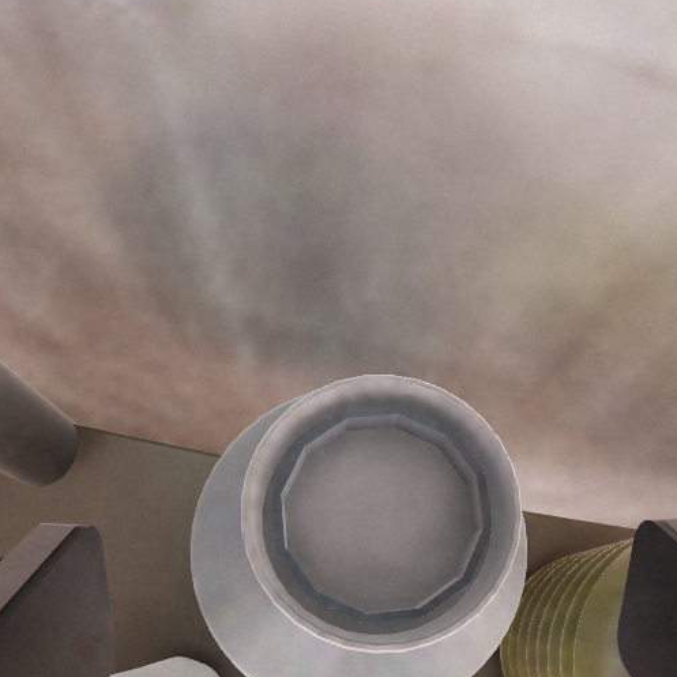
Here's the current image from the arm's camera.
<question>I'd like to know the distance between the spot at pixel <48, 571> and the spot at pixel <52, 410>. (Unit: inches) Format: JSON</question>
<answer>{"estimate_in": 9.8}</answer>
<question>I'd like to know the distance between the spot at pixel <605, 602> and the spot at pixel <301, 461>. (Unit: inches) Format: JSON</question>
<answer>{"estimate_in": 4.9}</answer>
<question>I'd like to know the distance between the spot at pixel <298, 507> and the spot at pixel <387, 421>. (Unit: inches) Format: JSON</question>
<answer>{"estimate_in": 0.8}</answer>
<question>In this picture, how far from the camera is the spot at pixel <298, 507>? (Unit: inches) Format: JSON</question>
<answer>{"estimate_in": 4.2}</answer>
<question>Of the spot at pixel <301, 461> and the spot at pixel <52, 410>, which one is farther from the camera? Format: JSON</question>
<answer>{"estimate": "spot at pixel <52, 410>"}</answer>
